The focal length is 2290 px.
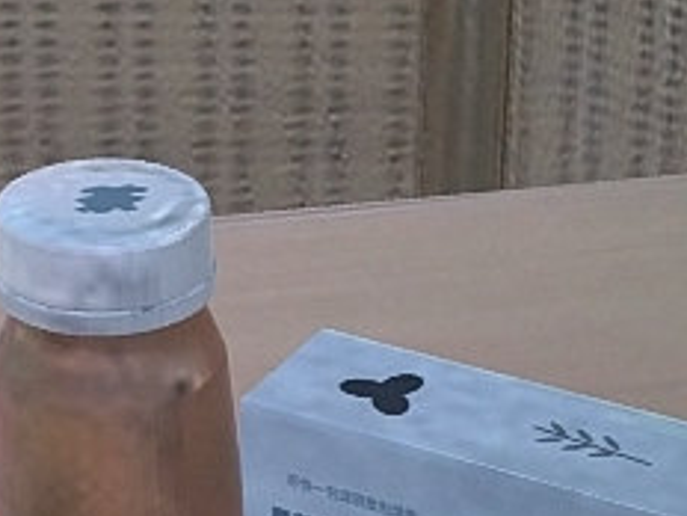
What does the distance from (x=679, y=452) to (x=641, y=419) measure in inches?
0.68

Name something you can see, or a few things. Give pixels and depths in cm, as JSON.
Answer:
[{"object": "white cookie box", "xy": [596, 511], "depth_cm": 53.7}]

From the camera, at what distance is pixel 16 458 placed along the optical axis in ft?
1.385

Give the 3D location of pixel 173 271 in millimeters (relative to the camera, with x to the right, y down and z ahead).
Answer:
(-30, 2, 409)

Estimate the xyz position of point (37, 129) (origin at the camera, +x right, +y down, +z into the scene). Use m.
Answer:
(-0.201, -0.085, 1.510)

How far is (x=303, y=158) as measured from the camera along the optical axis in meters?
1.517

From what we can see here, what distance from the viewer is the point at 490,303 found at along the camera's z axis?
2.396ft

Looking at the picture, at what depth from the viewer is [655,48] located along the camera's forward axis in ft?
4.381

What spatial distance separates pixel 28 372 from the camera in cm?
41.6

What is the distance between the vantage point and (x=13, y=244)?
1.338ft

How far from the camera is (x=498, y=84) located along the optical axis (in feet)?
4.806

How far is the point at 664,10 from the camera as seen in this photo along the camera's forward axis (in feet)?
4.333
